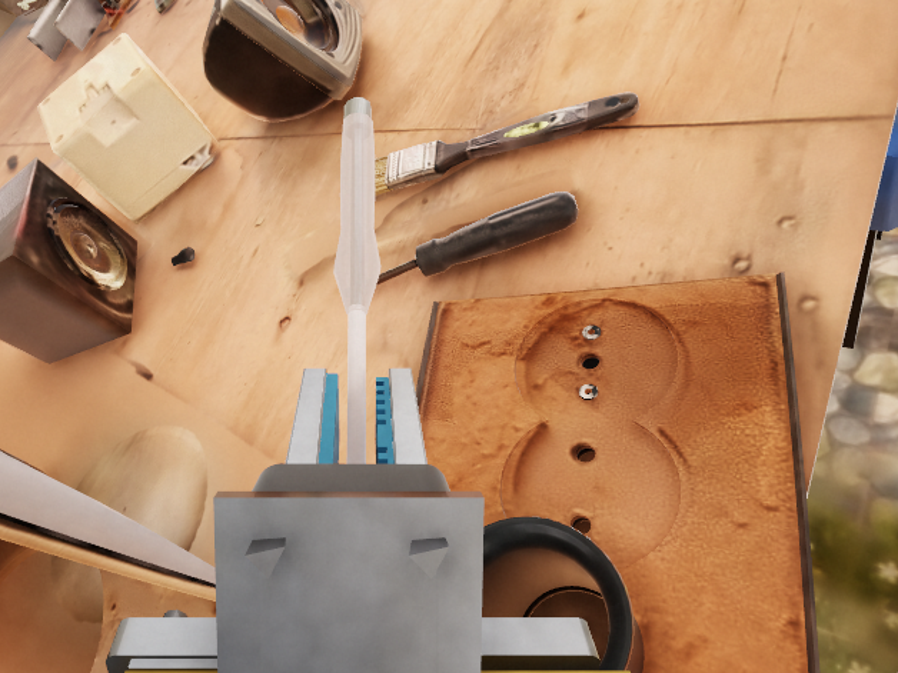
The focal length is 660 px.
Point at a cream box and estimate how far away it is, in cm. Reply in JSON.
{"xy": [96, 117], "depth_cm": 48.6}
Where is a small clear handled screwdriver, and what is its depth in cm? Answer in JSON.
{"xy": [358, 186], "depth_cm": 19.6}
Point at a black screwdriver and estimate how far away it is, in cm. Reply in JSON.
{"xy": [461, 249], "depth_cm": 35.0}
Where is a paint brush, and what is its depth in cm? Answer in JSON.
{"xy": [505, 139], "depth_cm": 38.5}
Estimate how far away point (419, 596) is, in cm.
6.7
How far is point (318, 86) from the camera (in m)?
0.481
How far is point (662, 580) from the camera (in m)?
0.230
